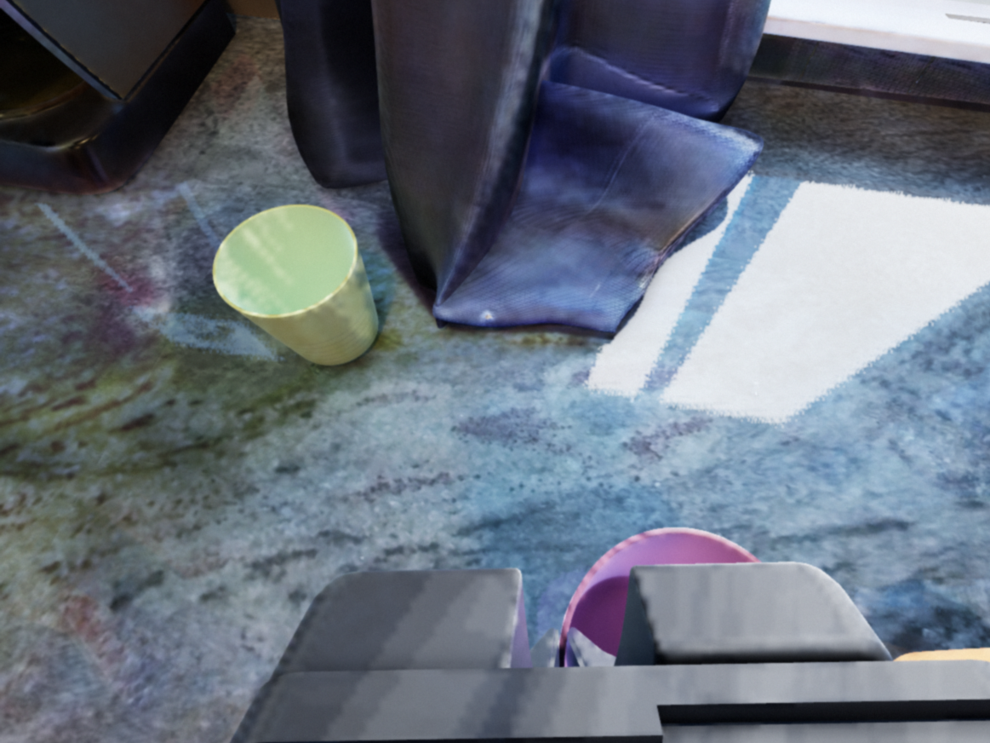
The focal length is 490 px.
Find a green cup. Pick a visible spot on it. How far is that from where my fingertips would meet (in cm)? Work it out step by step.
Where the fingertips would meet: at (561, 640), depth ≈ 14.6 cm
Green cup: at (312, 289), depth ≈ 33.6 cm
Forward = object depth - fingertip depth = 33.6 - 14.6 = 19.0 cm
Right of the fingertips ≈ -16.5 cm
Down from the fingertips ≈ -13.4 cm
Total distance = sqrt(forward^2 + right^2 + down^2) = sqrt(19.0^2 + (-16.5)^2 + (-13.4)^2) = 28.5 cm
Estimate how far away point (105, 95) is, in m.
0.38
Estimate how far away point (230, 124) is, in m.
0.43
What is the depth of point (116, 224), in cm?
37.7
